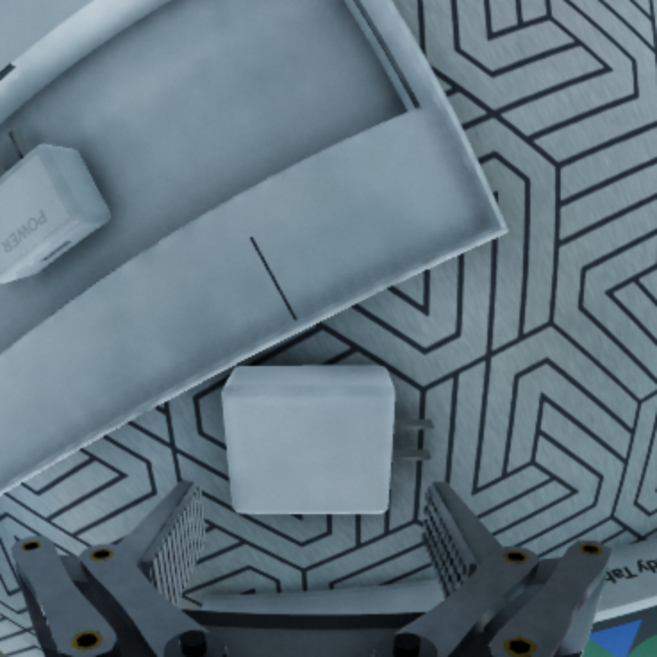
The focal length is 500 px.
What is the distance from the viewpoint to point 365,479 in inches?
6.60

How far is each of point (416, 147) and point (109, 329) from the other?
10.9 centimetres

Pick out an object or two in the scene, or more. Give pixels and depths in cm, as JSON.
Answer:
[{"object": "small white charger", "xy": [54, 199], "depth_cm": 14.0}]

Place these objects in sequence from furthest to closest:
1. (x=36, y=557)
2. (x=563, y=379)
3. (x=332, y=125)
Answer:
(x=563, y=379) → (x=332, y=125) → (x=36, y=557)

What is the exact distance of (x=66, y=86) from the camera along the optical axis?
156mm

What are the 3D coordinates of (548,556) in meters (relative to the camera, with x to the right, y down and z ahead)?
(0.109, 0.108, 0.209)

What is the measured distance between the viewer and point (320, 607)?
0.199m

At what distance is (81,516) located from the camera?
20.2 centimetres

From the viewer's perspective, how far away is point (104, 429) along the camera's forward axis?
150 millimetres

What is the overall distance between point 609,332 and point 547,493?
0.077m

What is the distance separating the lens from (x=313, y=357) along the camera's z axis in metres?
0.185

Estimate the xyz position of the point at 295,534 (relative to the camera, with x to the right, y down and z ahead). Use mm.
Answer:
(-14, 89, 203)

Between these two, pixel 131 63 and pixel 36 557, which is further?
pixel 131 63

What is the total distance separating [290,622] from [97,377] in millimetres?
106

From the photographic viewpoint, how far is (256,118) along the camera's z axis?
0.162 meters

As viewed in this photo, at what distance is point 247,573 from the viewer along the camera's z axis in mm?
209

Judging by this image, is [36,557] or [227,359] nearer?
[36,557]

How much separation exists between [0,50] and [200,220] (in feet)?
0.321
